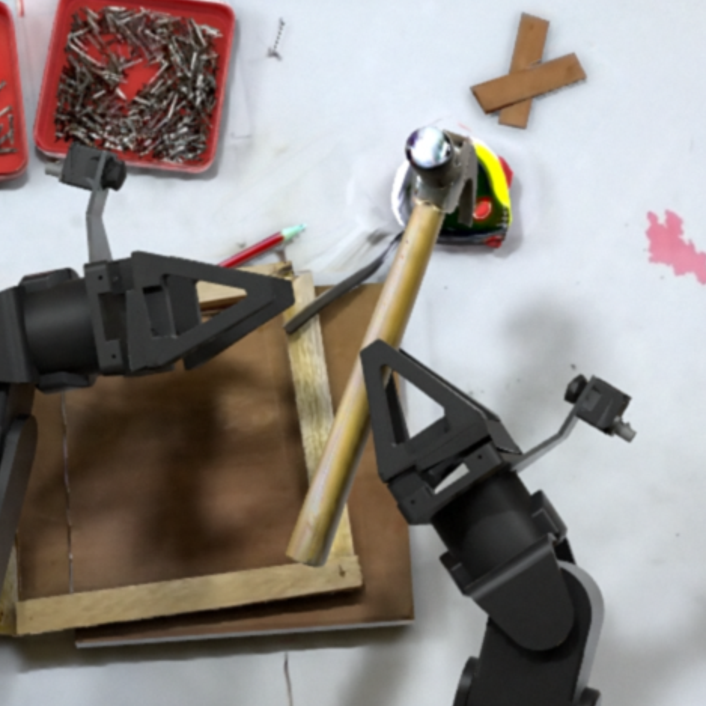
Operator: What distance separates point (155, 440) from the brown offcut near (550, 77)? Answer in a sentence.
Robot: As the crow flies, point (155, 440) to the brown offcut near (550, 77) is 0.36 metres.
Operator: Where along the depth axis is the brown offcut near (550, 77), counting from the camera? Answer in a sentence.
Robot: The distance between the camera and the brown offcut near (550, 77) comes out to 1.81 metres.
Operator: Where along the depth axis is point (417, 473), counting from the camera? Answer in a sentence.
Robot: In camera coordinates, point (417, 473) has a depth of 1.55 metres.
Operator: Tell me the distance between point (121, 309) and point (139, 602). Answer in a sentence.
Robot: The distance of point (121, 309) from point (139, 602) is about 0.20 metres.
